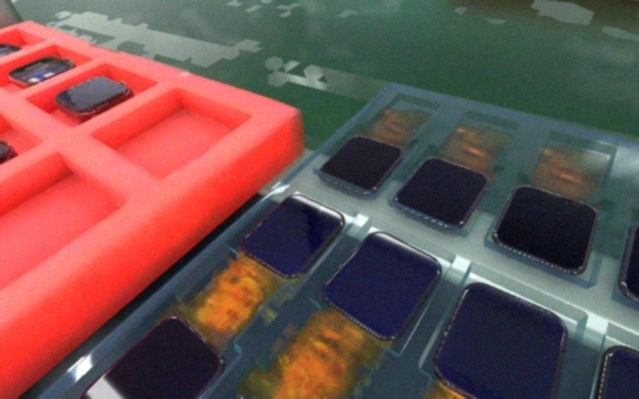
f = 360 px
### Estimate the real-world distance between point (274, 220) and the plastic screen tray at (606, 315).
123 millimetres

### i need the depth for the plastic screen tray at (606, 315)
113 millimetres

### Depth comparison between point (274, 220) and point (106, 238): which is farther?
Point (274, 220)

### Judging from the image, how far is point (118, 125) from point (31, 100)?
81 millimetres

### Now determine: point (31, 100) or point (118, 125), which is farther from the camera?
Point (31, 100)

